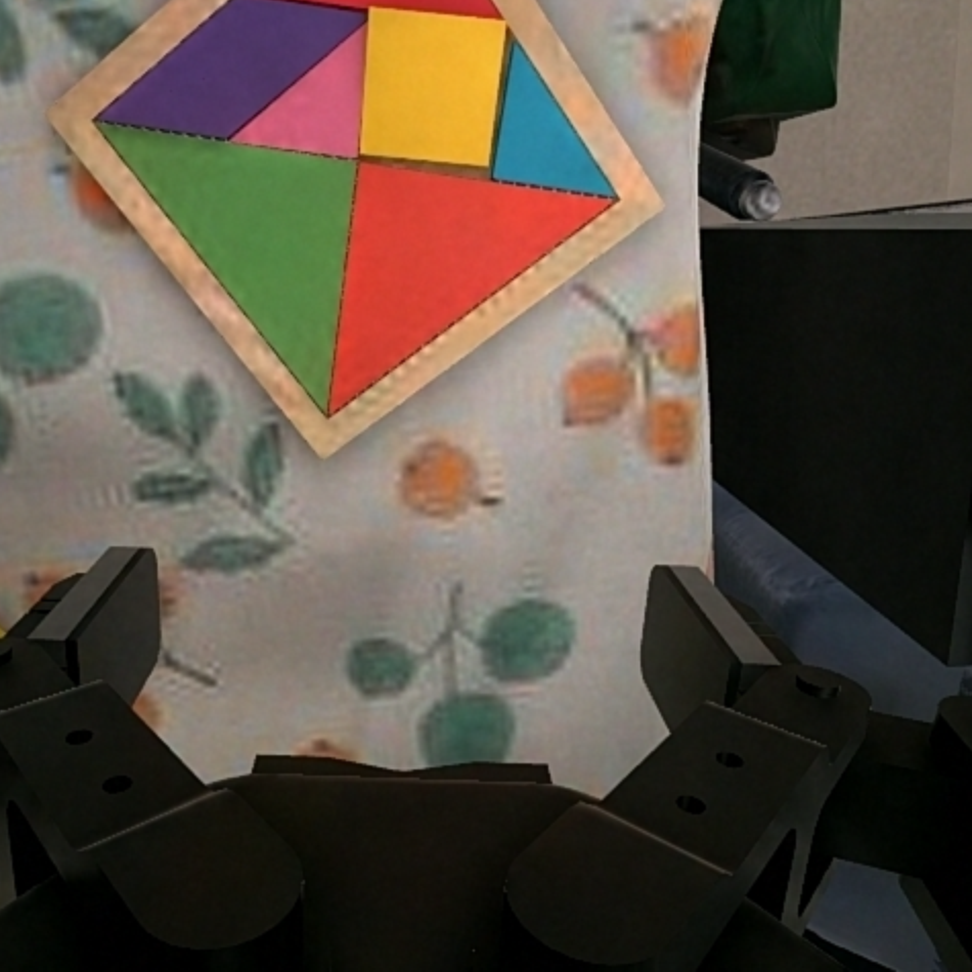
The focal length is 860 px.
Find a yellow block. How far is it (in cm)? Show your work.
Position in the image: (443, 80)
Edge pixels: (364, 80), (497, 93)
Size in the image = sqrt((497 - 364)^2 + (93 - 80)^2) = 134 px
Actual size: about 3.5 cm
Distance from the camera = focal length * actual size / size in the image = 860 * 3.5 / 134 = 22.5 cm
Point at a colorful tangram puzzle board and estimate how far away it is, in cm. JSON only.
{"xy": [107, 80], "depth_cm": 22.7}
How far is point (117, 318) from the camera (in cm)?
25.2
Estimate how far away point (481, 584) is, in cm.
27.5
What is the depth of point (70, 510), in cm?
26.8
